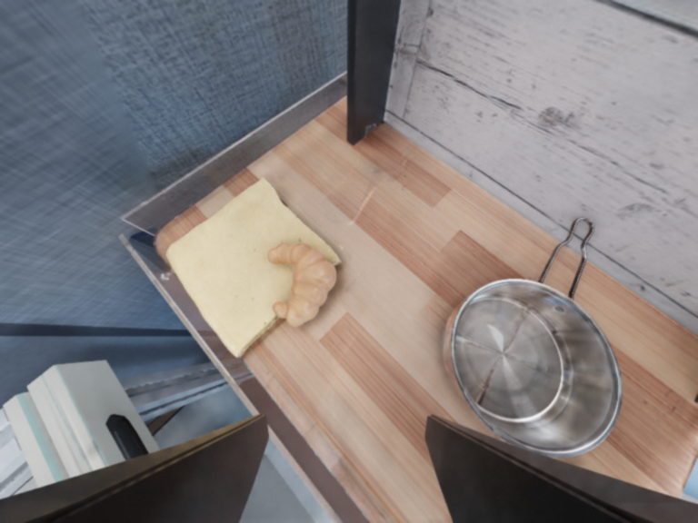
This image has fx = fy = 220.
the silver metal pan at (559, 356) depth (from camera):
15.7 cm
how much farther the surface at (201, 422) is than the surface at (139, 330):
13.2 cm
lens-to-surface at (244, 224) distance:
19.0 cm
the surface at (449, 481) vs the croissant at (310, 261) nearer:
The surface at (449, 481)
